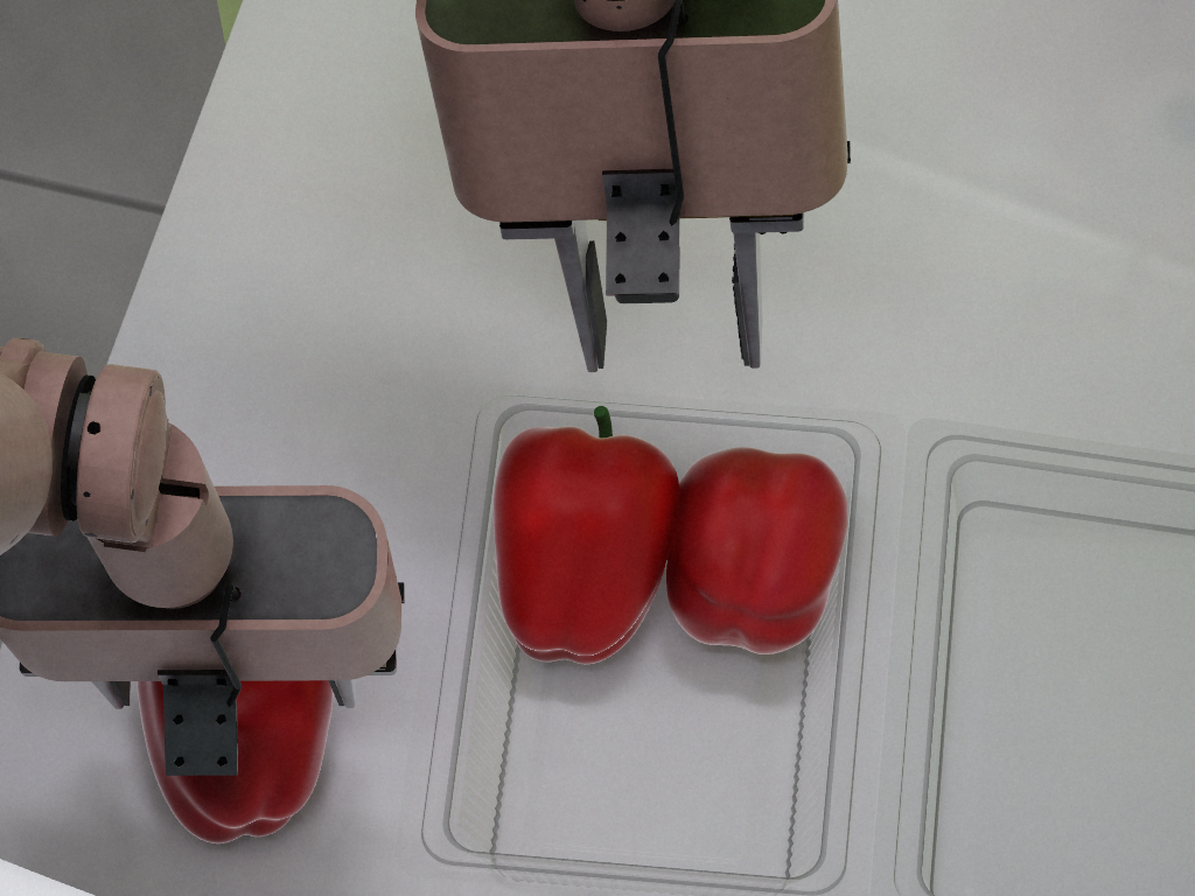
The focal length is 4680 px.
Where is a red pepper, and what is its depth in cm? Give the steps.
Position in the image: (622, 502)
Edge pixels: (586, 431), (586, 663)
Apparent size = 663 − 431 = 232 px
Actual size ≈ 9.8 cm
Distance = focal length × actual size ÷ apparent size = 4680 × 9.8 ÷ 232 = 197.7 cm
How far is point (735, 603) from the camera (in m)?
1.888
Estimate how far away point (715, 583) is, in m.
1.885
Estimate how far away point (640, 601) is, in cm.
190.0
